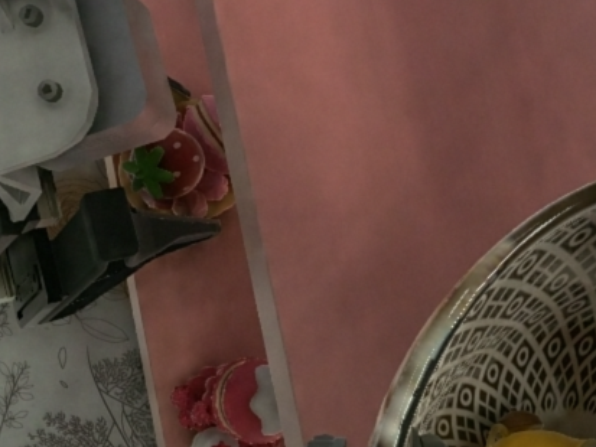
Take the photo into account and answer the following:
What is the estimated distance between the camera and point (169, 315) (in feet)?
1.373

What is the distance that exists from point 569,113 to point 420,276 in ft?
0.253

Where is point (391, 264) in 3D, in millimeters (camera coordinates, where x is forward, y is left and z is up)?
(272, -26, -11)

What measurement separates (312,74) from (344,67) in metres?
0.010

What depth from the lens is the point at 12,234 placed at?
12.15 inches

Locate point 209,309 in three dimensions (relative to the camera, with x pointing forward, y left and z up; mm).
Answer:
(425, 37, -36)

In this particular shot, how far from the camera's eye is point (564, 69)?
309 millimetres

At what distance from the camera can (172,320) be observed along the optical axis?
418 millimetres

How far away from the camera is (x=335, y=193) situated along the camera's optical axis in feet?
0.891

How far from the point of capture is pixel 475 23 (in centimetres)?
30.2

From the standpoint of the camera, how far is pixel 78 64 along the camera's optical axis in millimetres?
252

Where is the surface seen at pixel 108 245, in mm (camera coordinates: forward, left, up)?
(301, 55, -7)

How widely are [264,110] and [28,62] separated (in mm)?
60

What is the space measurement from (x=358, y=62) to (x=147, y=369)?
0.186m

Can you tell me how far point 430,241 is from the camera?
10.92 inches

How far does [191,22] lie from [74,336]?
0.147 metres

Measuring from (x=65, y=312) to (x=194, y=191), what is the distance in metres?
0.069

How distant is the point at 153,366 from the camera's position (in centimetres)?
41.1
